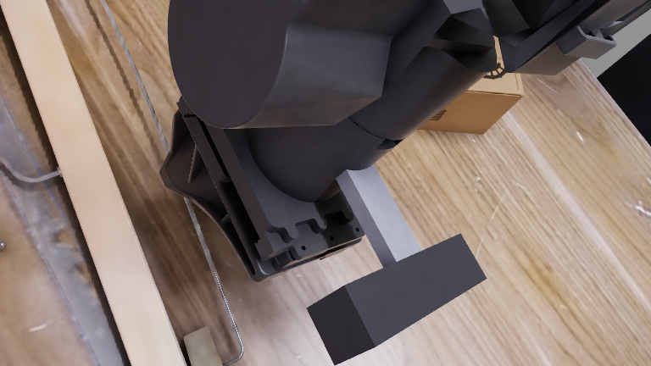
**how much deeper in the frame is the long wooden clip hanger @ (52, 86) than pixel (226, 35)
(in cm)**
20.3 cm

**How far is pixel (354, 61) from me, looking through this camera, in cm?**
16.2 cm

**Range to pixel (78, 99), in cm?**
35.9 cm

